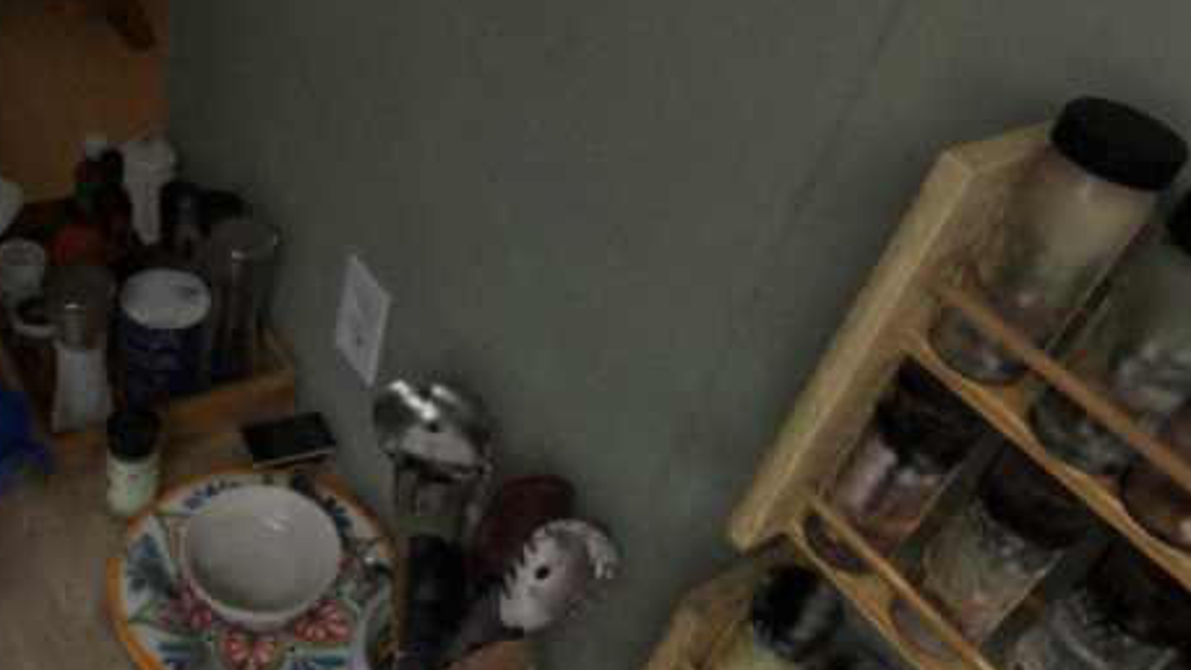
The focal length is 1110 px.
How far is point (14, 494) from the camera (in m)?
1.06
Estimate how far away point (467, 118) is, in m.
0.83
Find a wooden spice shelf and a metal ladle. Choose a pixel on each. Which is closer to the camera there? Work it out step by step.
Wooden spice shelf: at (866, 337), depth ≈ 46.4 cm
Metal ladle: at (420, 415), depth ≈ 85.4 cm
Depths: 46.4 < 85.4
Answer: wooden spice shelf
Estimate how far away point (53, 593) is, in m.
0.99
